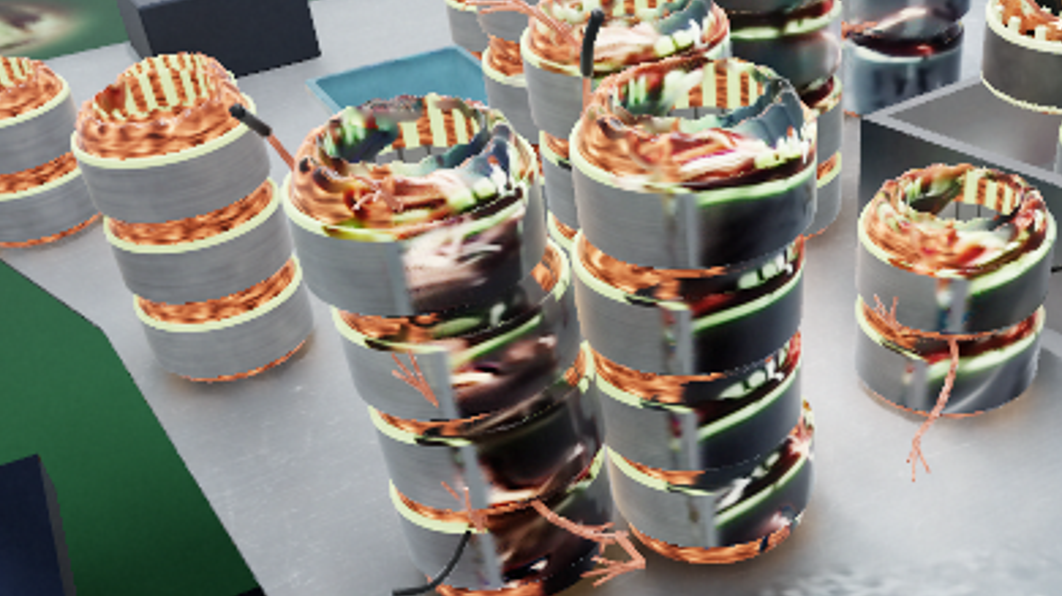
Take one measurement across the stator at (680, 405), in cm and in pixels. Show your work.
Physical size ≈ 10.3 cm
Endpoints: (602, 410), (803, 398)
Size in the image = √((803 - 602)² + (410 - 398)²) = 201 px
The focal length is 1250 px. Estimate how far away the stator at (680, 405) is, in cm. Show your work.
Distance from the camera = focal length · physical size / size in the image = 1250 · 10.3 / 201 = 64.1 cm
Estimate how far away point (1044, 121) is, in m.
0.957
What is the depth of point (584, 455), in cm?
61.0
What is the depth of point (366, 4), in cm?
144.9
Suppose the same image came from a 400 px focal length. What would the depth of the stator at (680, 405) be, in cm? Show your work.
Distance from the camera = focal length · physical size / size in the image = 400 · 10.3 / 201 = 20.5 cm
